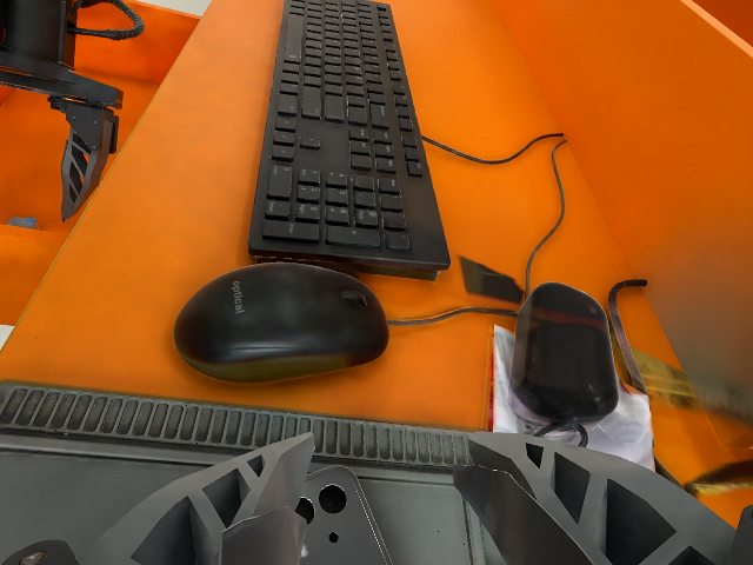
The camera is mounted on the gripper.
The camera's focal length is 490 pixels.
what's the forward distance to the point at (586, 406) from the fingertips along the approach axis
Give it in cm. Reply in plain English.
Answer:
Roughly 12 cm ahead of the tips.
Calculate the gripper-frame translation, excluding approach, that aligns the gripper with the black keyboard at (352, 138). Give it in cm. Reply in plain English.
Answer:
2 cm left and 11 cm up in the gripper's frame.
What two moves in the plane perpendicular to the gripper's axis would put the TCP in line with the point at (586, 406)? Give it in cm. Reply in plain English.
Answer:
The alignment correction needed for the point at (586, 406) in the tool frame is 10 cm right and 4 cm down.
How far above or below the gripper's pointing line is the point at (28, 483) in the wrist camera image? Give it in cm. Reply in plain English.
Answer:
Approximately 4 cm down.
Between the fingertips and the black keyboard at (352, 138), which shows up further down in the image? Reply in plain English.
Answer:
In the image, the fingertips appear further down.
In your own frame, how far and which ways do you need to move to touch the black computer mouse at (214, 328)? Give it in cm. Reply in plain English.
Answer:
The black computer mouse at (214, 328) is 8 cm left, 0 cm up and 11 cm forward.
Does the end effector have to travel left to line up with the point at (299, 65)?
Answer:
yes
